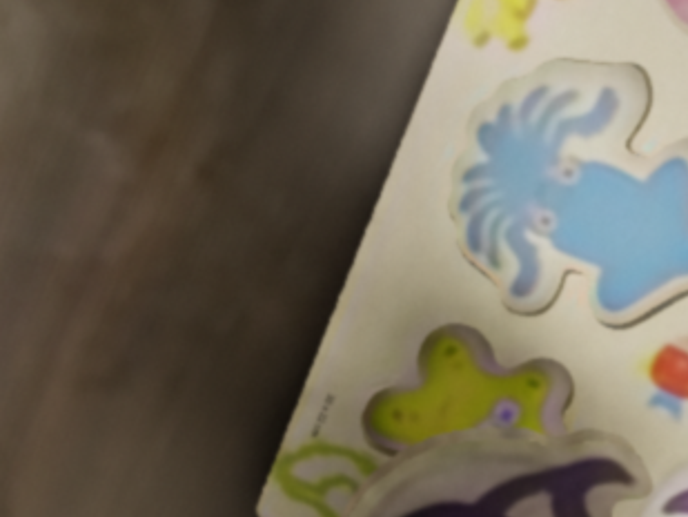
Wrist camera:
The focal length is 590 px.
Farther one, point (x=664, y=357) or point (x=457, y=482)?
point (x=664, y=357)
Farther one, point (x=544, y=52) or point (x=297, y=210)?
point (x=297, y=210)
Estimate the distance between the camera and point (x=239, y=344).
15.3 centimeters
